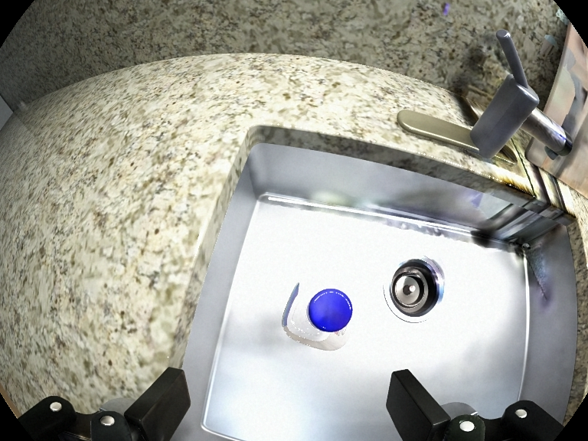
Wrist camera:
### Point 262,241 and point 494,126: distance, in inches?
13.9

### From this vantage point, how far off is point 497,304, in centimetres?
30.3

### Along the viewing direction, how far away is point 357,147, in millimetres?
239

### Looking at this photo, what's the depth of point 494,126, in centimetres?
17.8

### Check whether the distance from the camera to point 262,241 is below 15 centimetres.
Nope.

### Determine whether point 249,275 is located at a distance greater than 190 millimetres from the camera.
Yep.

